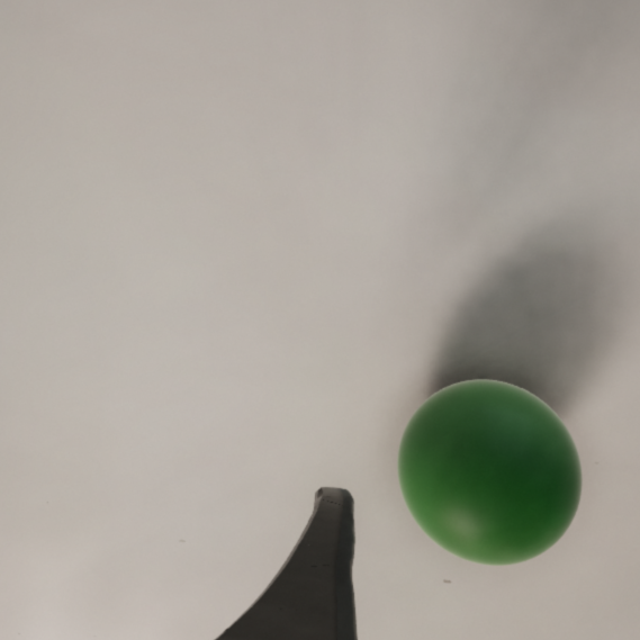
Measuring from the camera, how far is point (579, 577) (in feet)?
0.581

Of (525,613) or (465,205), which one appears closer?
(465,205)

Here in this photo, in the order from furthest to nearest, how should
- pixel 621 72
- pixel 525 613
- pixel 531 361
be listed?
pixel 525 613 → pixel 531 361 → pixel 621 72

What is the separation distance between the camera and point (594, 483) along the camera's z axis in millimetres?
169

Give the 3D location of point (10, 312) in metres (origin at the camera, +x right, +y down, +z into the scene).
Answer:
(-0.092, -0.002, 0.168)

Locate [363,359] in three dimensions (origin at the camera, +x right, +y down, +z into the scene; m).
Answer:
(0.012, 0.011, 0.164)

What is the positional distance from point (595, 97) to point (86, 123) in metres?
0.132

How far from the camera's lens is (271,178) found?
153 mm

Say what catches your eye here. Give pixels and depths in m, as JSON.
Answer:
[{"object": "green ball", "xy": [456, 474], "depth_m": 0.127}]

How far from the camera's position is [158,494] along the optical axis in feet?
0.591

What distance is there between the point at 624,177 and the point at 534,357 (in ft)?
0.170

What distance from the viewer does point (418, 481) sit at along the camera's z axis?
13.4 cm

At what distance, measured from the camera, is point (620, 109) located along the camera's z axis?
0.469ft

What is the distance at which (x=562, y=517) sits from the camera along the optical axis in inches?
5.05

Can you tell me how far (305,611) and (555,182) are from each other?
12.2cm

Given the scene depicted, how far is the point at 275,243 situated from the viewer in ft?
0.516

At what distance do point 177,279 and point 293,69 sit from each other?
0.213ft

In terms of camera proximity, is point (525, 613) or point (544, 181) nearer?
point (544, 181)
